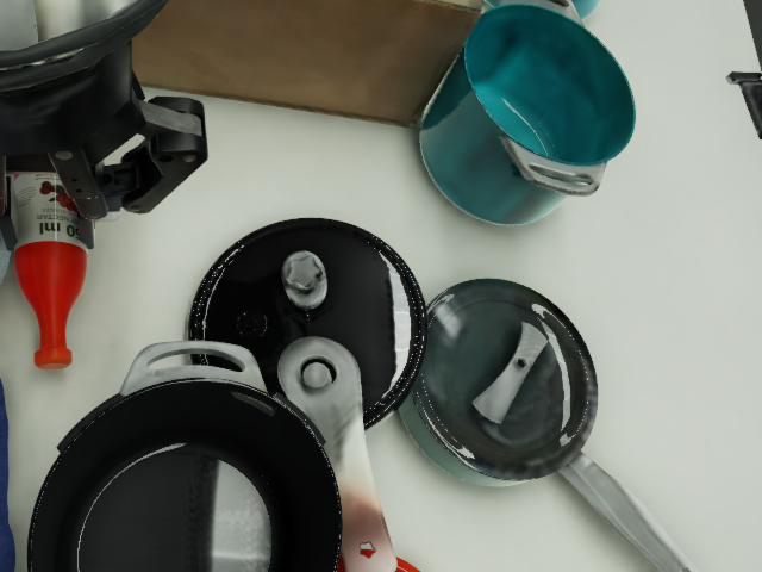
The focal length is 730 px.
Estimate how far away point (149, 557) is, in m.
0.33
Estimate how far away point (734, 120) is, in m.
0.58
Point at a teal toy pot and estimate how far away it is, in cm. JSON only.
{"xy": [506, 111], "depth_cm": 50.8}
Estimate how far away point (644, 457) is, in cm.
43.6
